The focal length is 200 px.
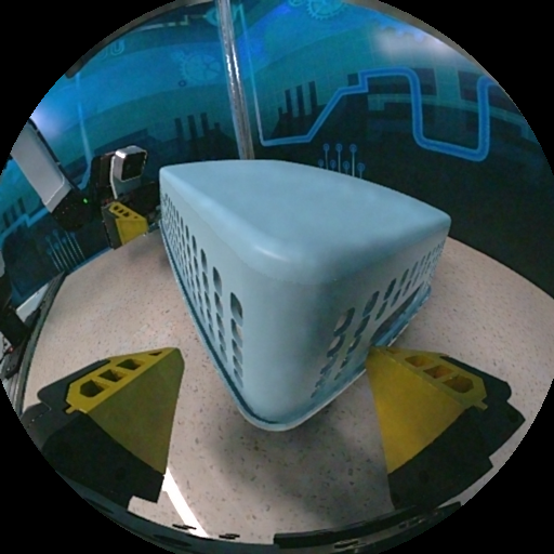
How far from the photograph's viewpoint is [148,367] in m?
0.06

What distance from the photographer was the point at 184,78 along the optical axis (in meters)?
0.36

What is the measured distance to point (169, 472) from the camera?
0.07 meters

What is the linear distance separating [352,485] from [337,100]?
537 millimetres

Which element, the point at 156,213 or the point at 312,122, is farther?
the point at 312,122

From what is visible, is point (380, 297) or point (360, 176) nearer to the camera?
point (380, 297)

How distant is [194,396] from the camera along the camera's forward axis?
124mm

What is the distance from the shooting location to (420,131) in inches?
8.31

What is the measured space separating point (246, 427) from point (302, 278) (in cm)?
12.0

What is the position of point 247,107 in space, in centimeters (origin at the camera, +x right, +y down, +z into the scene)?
(-9.9, -56.1, 50.4)

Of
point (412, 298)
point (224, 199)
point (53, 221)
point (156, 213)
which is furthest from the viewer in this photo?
point (53, 221)

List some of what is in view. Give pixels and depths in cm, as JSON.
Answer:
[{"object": "light blue plastic basket", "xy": [314, 219], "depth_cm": 5.4}]

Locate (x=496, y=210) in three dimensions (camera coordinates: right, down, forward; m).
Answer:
(0.332, -0.101, 0.165)

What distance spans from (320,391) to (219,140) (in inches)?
28.23

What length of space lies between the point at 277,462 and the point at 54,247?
2.505 feet

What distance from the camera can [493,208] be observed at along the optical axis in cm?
16.7

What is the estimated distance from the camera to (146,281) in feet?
0.85

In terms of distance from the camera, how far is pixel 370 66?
0.633ft
